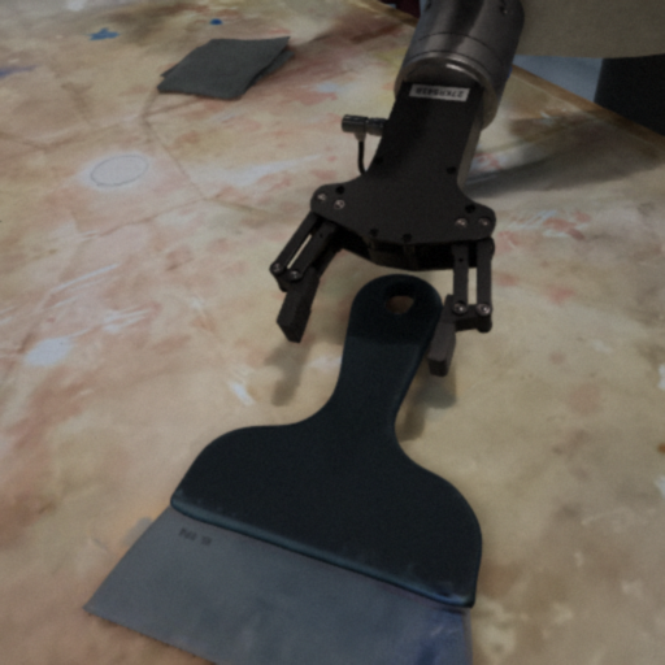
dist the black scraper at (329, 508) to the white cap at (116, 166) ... 40 cm.
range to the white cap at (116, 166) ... 55 cm.
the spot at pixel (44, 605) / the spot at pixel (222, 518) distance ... 8 cm.
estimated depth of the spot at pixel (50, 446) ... 34 cm.
